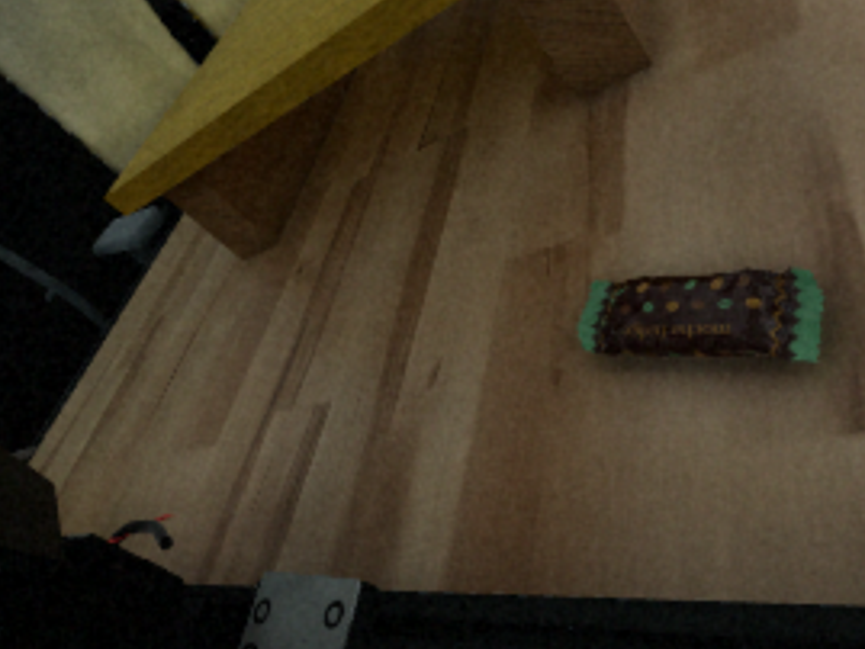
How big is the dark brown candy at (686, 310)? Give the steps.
Physical size ≈ 7.4 cm
Edges: (585, 307), (819, 315)
Size in the image = √((819 − 585)² + (315 − 307)²) = 234 px
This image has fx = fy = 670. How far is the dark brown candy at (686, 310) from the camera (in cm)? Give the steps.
Distance from the camera = focal length × physical size ÷ size in the image = 670 × 7.4 ÷ 234 = 21.2 cm
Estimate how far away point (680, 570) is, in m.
0.17
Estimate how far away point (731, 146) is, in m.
0.26
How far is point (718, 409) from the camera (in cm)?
19.5
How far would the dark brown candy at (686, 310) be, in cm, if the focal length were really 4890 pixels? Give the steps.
Distance from the camera = focal length × physical size ÷ size in the image = 4890 × 7.4 ÷ 234 = 154.6 cm
